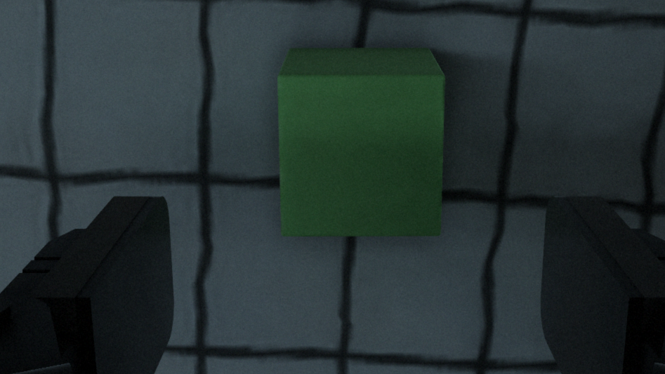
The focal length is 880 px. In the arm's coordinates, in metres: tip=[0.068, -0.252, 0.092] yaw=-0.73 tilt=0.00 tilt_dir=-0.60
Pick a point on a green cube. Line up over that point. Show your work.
Green cube: pixel (362, 140)
Where the gripper would land: (354, 153)
Error right in the image ≈ 0.002 m
Error up in the image ≈ 0.003 m
Image right, in the arm's axes = (cos(yaw), sin(yaw)) = (cos(-0.73), sin(-0.73)) = (0.745, -0.667)
Image up, in the arm's axes = (-sin(yaw), cos(yaw)) = (0.667, 0.745)
Move = error right × image right + error up × image up = 0.002 × (0.745, -0.667) + 0.003 × (0.667, 0.745) = (0.003, 0.001) m
Goal = tip + move = (0.068, -0.252) + (0.003, 0.001) = (0.071, -0.251) m
Length of the move = √(0.003² + 0.001²) = 0.003 m
Lined up before the move (within 0.02 m)? 0.003 < 0.02, so yes
